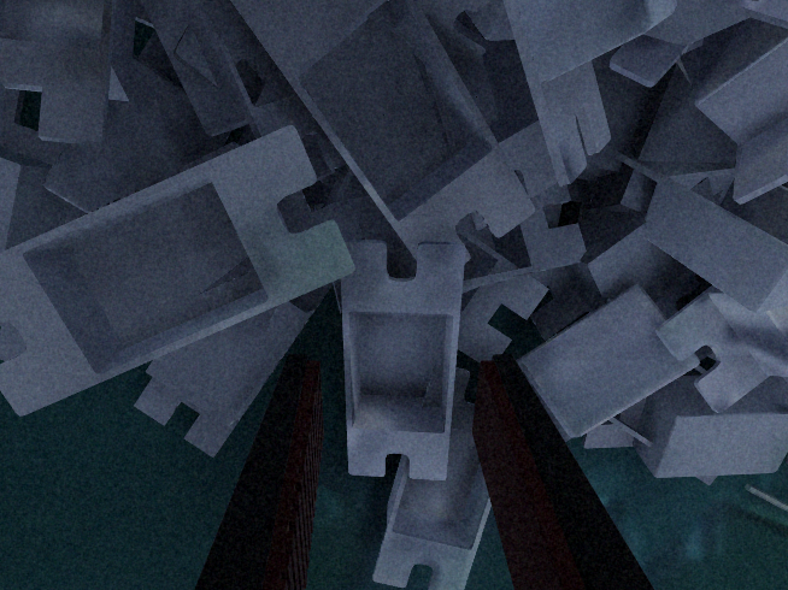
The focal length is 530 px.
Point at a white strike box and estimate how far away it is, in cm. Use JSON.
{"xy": [390, 332], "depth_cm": 12.9}
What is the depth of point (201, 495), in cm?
14.7
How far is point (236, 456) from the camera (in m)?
0.146
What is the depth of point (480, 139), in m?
0.102
